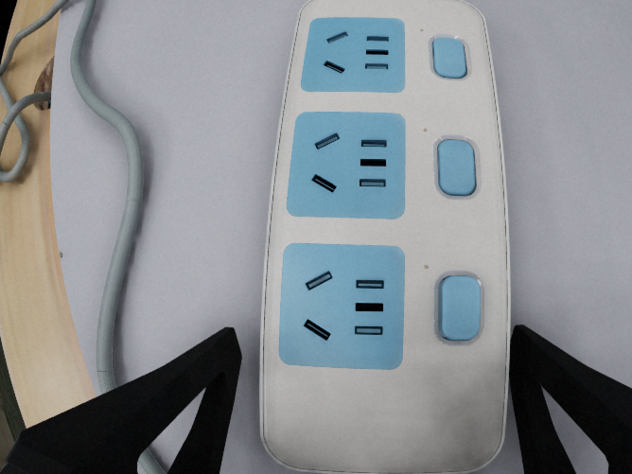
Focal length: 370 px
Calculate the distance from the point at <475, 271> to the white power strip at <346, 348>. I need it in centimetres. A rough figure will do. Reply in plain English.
Roughly 4 centimeters in a straight line.
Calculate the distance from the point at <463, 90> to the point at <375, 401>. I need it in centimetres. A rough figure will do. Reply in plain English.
Roughly 10 centimeters in a straight line.
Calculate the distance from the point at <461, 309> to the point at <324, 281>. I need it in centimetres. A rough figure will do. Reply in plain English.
Roughly 4 centimeters in a straight line.
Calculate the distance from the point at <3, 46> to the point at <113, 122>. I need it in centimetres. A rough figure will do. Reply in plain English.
Roughly 142 centimeters in a straight line.
